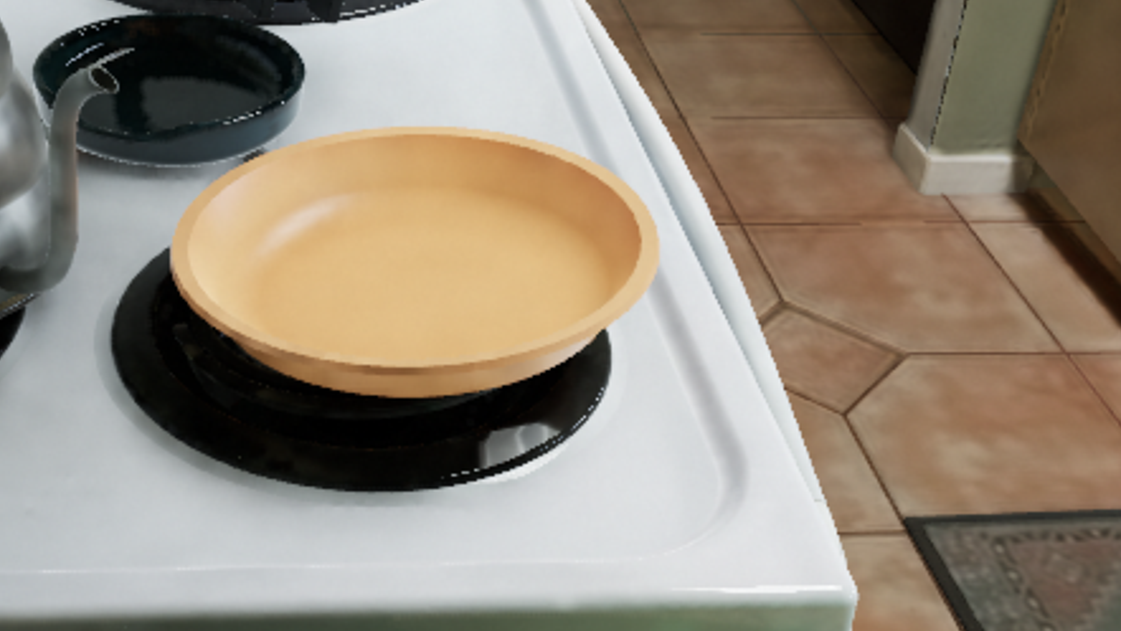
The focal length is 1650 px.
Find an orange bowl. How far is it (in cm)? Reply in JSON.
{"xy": [531, 236], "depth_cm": 66.2}
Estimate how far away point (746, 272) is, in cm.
239.5
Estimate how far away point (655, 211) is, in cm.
71.9
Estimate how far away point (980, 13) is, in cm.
247.0
